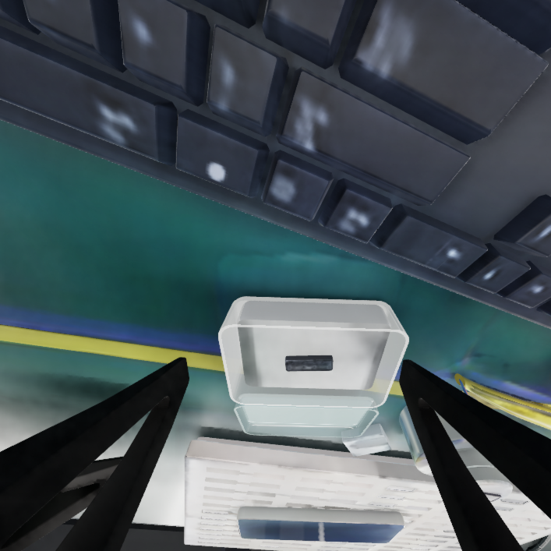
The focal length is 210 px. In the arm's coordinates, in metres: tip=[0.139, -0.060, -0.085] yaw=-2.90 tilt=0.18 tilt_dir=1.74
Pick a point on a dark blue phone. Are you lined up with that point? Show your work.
Dark blue phone: at (378, 531)
Spot straight below the gripper: (295, 348)
Error right in the image: about 0.086 m
Error up in the image: about -0.244 m
Image right, in the arm's axes = (cos(yaw), sin(yaw)) = (cos(-2.90), sin(-2.90)) = (-0.971, -0.239)
Image up, in the arm's axes = (-sin(yaw), cos(yaw)) = (0.239, -0.971)
Move = error right * image right + error up * image up = 0.086 * (-0.971, -0.239) + (-0.244) * (0.239, -0.971) = (-0.142, 0.216) m
Goal = tip + move = (0.139, -0.060) + (-0.142, 0.216) = (-0.003, 0.156) m
Length of the move = sqrt((-0.142)^2 + 0.216^2) = 0.258 m
Lined up (within 0.02 m)? 0.258 >= 0.02, so no
